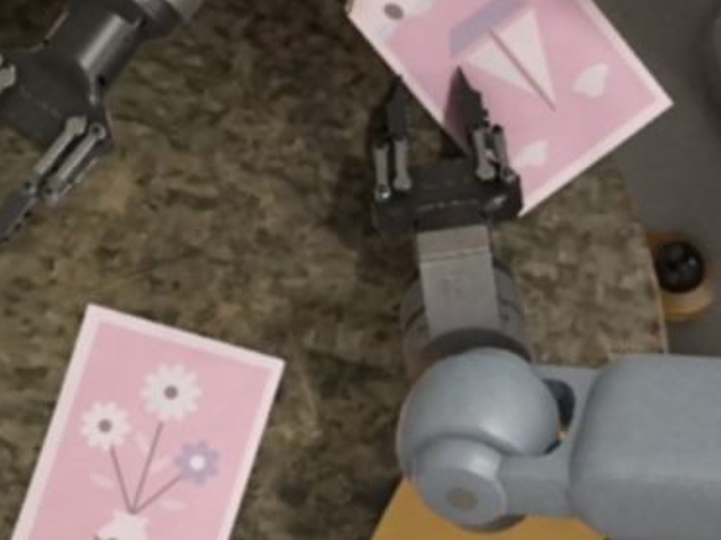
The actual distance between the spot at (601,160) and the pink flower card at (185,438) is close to 1.0 ft.
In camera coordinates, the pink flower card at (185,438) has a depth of 9.2 ft.
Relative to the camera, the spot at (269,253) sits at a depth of 9.3 ft.
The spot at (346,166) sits 9.3 ft from the camera.
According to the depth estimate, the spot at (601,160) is 9.3 ft from the camera.
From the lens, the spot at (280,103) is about 9.4 ft away.
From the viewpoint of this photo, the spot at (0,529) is 9.2 ft away.
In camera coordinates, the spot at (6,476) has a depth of 9.2 ft.
